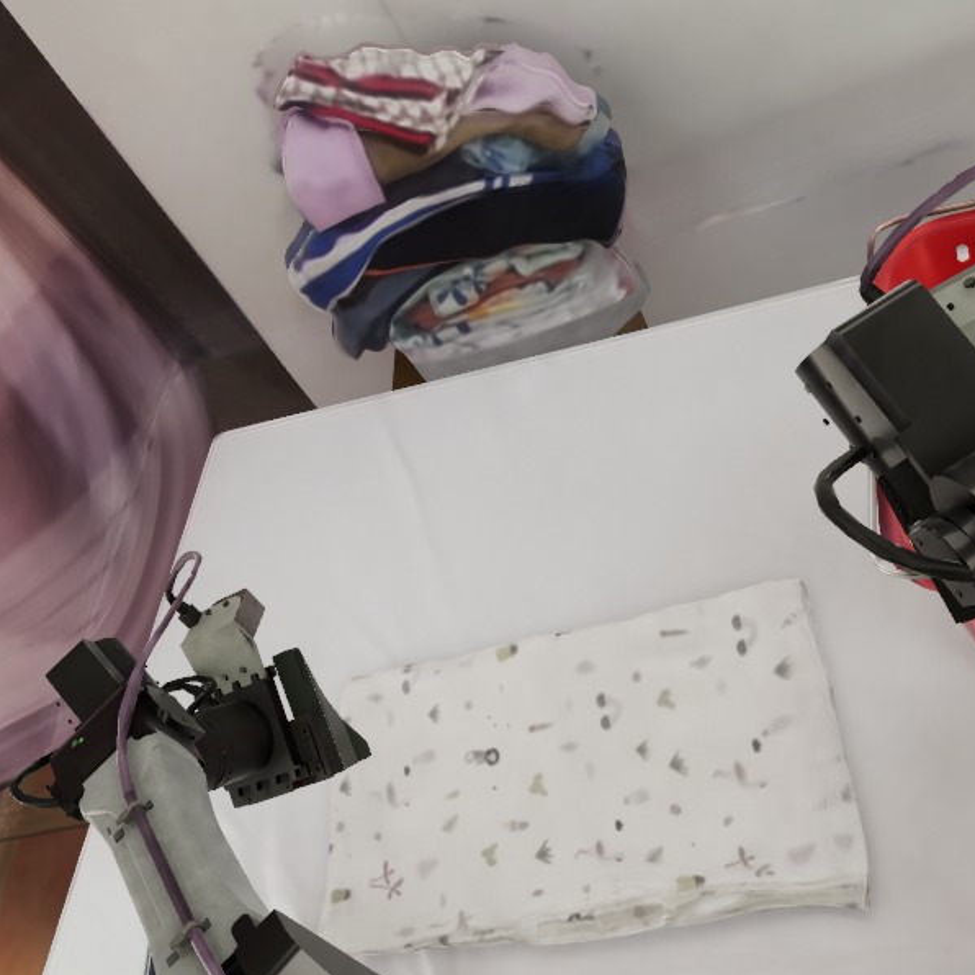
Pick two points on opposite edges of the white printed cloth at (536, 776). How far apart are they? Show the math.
Physical size ≈ 48.3 cm
Endpoints: (330, 801), (843, 741)
Apparent size = √((843 − 330)² + (801 − 741)²) = 516 px
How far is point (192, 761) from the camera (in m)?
0.64
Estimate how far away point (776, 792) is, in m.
0.85
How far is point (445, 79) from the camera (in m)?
1.37
